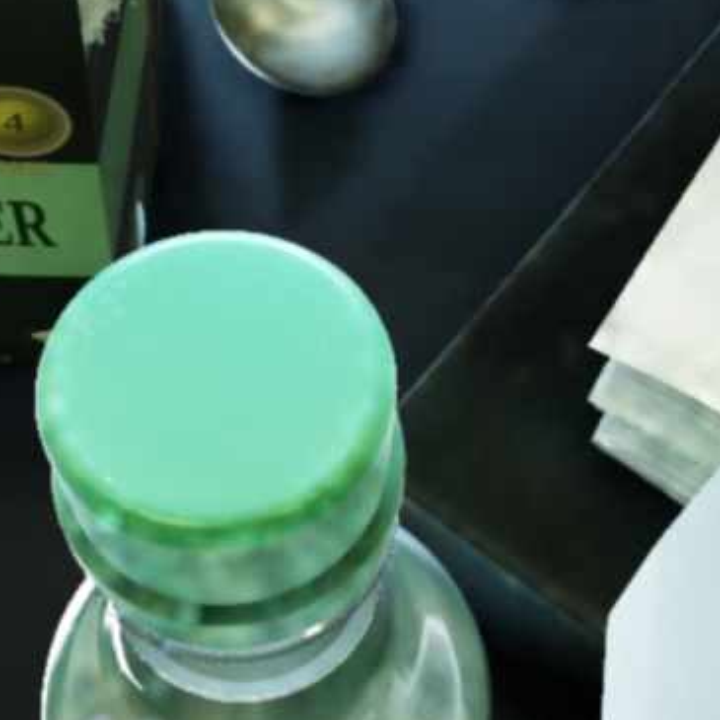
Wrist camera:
The point at (174,630) is farther from the camera than the point at (713,600) by three centimetres.
The image puts the point at (555,267) at a depth of twenty-six centimetres.
Checking the point at (488,367) against the point at (649,628), the one with less depth is the point at (649,628).
The point at (241,575) and the point at (490,539) sit about thirteen centimetres from each other.
